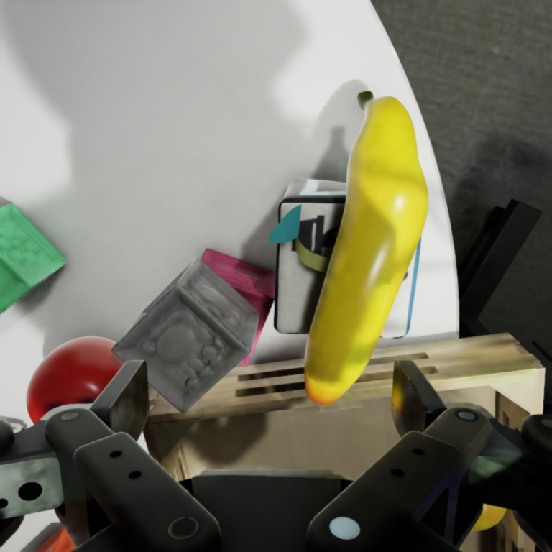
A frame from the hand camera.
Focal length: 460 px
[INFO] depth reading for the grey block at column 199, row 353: 24.7 cm
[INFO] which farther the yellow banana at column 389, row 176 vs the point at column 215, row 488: the yellow banana at column 389, row 176
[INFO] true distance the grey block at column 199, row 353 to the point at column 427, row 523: 16.6 cm
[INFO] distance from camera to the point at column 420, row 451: 9.5 cm
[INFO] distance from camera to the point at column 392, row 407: 16.2 cm
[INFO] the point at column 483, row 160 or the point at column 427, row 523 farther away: the point at column 483, row 160
